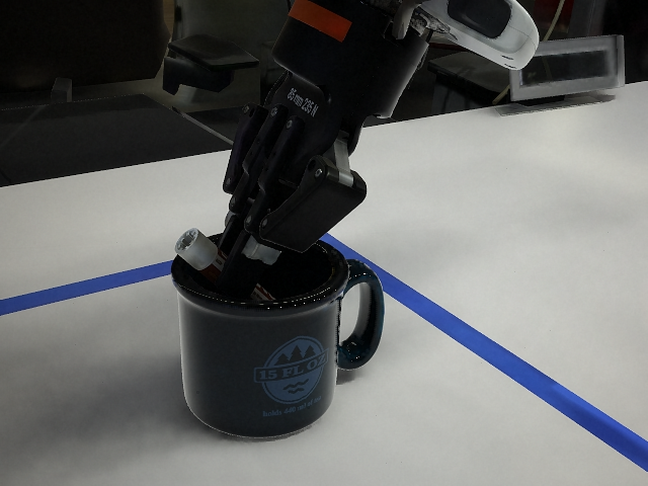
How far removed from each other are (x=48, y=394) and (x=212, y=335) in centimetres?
13.3

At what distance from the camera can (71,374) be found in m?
0.52

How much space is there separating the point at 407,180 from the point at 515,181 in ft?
0.40

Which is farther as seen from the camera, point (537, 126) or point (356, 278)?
point (537, 126)

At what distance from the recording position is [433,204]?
818 mm

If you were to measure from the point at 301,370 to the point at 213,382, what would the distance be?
0.166 feet

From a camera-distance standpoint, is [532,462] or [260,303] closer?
[260,303]

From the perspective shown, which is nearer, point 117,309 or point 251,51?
point 117,309

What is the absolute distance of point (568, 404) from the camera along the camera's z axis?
513 mm

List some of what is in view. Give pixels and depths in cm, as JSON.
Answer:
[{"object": "dark mug", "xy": [294, 360], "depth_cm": 44.9}, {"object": "marker", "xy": [193, 246], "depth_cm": 44.3}]

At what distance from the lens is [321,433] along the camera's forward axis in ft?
1.56

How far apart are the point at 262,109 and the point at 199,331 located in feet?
0.45

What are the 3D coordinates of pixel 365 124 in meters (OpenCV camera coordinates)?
(0.097, -0.283, 1.907)

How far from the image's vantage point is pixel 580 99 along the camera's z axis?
4.012 feet

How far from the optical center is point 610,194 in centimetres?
86.2

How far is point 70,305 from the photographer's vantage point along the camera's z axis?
1.978ft

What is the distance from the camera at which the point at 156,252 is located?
0.69 m

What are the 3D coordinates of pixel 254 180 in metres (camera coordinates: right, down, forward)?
(-0.040, -0.036, 0.459)
